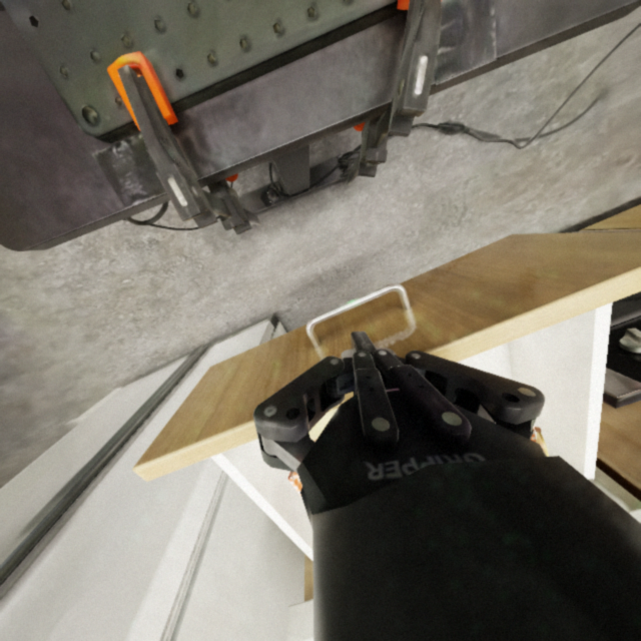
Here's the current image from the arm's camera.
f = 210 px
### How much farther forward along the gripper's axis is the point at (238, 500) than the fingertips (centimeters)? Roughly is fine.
About 8 cm.

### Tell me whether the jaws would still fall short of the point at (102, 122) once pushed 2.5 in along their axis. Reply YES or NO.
NO.

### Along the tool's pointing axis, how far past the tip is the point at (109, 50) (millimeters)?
About 47 mm.

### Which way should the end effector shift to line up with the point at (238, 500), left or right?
Left.

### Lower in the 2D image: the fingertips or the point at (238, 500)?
The point at (238, 500).

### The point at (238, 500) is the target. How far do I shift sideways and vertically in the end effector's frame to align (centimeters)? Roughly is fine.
Left 17 cm / down 34 cm.

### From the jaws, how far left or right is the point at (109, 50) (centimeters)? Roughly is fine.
Left 18 cm.

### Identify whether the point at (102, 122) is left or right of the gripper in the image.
Left.

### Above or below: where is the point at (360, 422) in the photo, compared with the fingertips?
Below.

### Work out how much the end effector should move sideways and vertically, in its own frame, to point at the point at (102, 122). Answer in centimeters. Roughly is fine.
Left 20 cm / up 17 cm.

